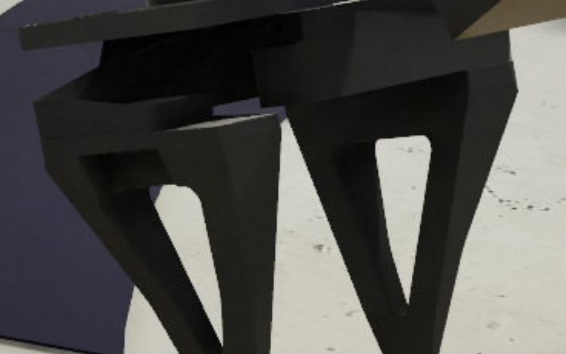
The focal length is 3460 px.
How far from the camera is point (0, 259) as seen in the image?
100.7 centimetres

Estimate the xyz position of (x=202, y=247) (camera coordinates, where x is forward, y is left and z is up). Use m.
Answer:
(1.046, 0.024, -0.021)

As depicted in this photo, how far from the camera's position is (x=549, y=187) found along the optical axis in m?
1.140

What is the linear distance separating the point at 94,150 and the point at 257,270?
0.160 feet

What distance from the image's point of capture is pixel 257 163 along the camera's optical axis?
2.612 ft

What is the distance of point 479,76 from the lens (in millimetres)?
847

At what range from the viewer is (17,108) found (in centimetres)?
113.1

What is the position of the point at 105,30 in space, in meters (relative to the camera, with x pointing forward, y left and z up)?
(0.810, 0.042, 0.034)

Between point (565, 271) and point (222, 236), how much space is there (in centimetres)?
28.6

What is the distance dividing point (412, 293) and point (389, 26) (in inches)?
2.93

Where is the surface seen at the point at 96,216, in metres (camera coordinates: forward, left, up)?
(0.831, 0.045, -0.009)

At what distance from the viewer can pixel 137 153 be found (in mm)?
821

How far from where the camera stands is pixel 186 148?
793 millimetres

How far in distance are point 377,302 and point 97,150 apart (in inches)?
3.86

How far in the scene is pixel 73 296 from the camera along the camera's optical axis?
988 mm

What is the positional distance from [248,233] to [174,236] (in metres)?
0.251

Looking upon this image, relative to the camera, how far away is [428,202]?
0.859m

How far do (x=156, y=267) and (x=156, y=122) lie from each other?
44mm
